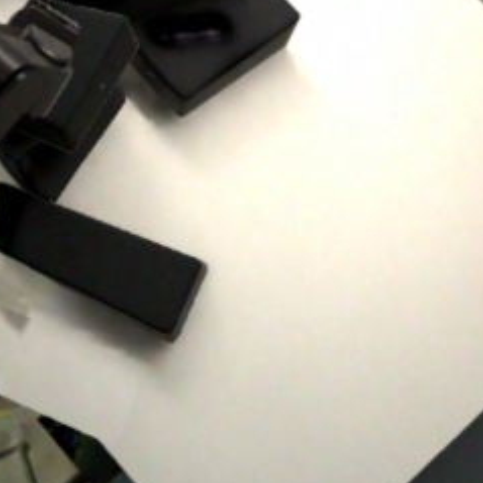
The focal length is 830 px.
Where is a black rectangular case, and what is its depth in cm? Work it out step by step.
Location: (81, 243)
Opposite edges: (74, 292), (104, 222)
Size in the image = sqrt((104 - 74)^2 + (292 - 222)^2) = 76 px
Actual size ≈ 11.3 cm
Depth = focal length * actual size / size in the image = 830 * 11.3 / 76 = 123.4 cm
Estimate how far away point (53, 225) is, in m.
1.23
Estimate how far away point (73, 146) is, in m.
1.17
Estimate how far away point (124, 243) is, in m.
1.23
